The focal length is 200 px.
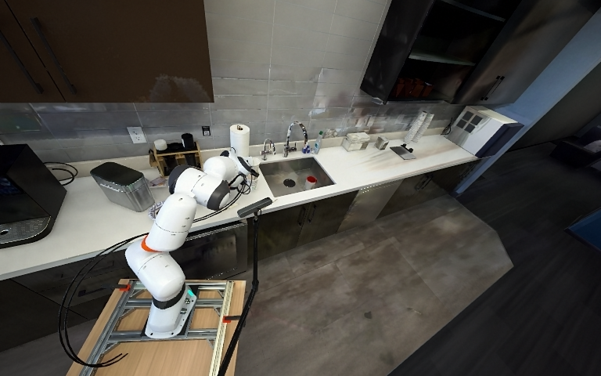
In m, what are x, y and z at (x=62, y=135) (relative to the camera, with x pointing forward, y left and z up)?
(1.113, 1.317, 0.288)

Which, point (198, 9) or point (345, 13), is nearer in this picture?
point (198, 9)

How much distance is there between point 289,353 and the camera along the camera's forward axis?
4.988 ft

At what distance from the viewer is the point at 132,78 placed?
0.83m

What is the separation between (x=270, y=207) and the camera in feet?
4.55

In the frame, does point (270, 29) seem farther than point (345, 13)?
No

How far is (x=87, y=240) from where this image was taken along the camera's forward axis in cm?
101.4

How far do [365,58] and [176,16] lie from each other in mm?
1353

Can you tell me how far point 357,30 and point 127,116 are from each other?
1.60 m

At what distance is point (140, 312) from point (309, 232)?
1.31m

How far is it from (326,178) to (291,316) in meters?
1.21

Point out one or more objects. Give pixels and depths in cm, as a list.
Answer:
- drip tray (34, 233): 95.6 cm
- drawer (39, 277): 95.9 cm
- steel bin (131, 192): 107.0 cm
- cabinet door (318, 225): 191.3 cm

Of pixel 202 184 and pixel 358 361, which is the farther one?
pixel 358 361

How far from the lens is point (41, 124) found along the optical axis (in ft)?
3.44

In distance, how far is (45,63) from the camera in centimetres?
70.2

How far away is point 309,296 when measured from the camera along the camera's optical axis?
72.37 inches

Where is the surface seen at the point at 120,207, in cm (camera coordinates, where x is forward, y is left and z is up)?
(118.0, 105.6, -11.2)

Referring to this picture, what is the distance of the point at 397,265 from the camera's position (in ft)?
7.38
